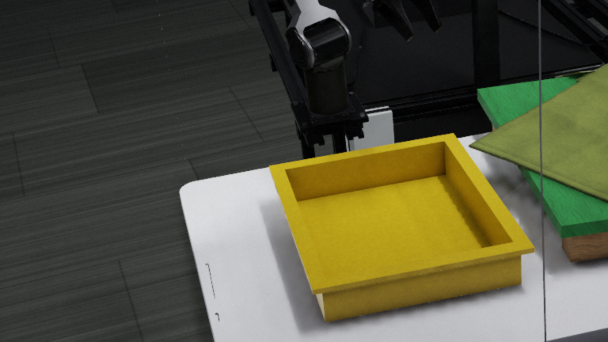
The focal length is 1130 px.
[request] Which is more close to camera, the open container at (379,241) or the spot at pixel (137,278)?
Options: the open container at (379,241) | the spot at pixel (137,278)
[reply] the open container at (379,241)
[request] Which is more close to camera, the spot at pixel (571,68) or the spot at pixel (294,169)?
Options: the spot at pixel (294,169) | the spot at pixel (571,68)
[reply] the spot at pixel (294,169)
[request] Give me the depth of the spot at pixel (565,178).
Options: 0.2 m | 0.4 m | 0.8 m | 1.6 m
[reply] 1.6 m
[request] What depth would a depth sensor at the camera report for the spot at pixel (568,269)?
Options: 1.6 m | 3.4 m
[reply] 1.6 m
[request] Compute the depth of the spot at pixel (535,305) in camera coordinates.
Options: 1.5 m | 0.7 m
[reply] 1.5 m
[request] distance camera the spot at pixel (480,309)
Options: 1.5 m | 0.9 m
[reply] 1.5 m
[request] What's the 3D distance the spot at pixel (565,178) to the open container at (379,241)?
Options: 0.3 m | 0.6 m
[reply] 0.3 m
